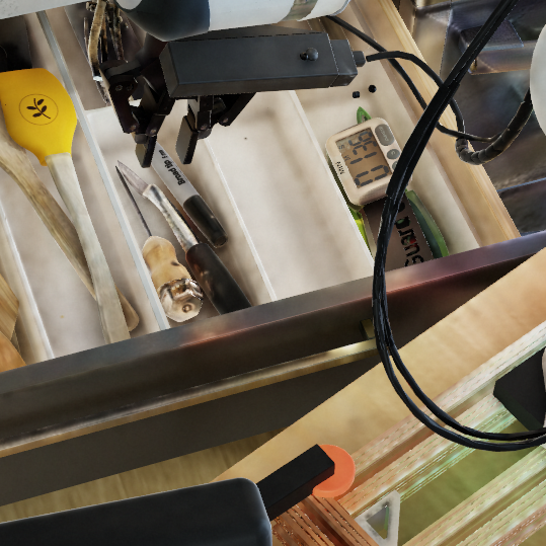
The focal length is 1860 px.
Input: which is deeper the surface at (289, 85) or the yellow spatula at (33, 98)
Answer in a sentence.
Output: The yellow spatula at (33, 98), it's more distant.
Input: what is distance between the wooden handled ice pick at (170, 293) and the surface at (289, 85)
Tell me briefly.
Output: Roughly 0.24 meters in a straight line.
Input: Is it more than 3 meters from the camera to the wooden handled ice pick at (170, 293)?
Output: No.
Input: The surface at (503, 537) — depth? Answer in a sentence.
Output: Its depth is about 1.26 meters.
